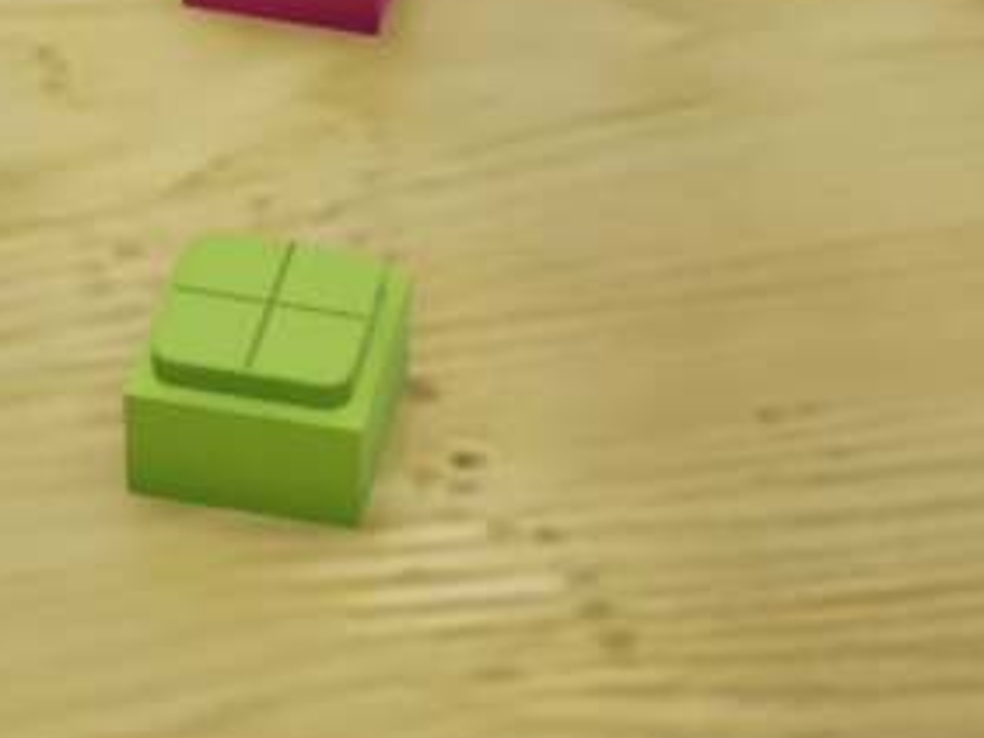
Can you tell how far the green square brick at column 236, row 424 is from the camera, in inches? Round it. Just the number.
16
